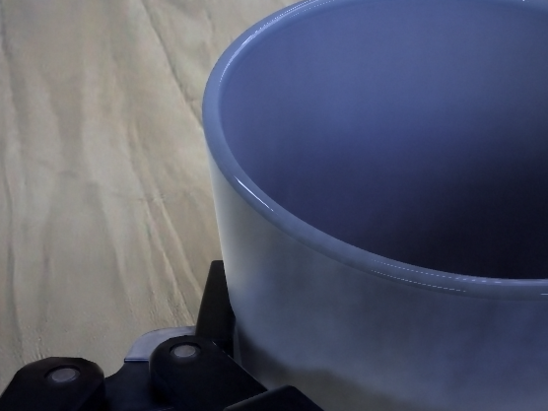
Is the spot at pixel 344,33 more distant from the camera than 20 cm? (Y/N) N
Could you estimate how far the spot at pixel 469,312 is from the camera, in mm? 86 mm
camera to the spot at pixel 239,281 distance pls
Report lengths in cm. 11.6 cm
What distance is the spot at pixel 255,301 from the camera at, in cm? 11.2 cm
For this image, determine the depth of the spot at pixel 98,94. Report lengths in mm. 334 mm
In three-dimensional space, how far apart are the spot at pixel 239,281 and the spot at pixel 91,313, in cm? 18.6 cm
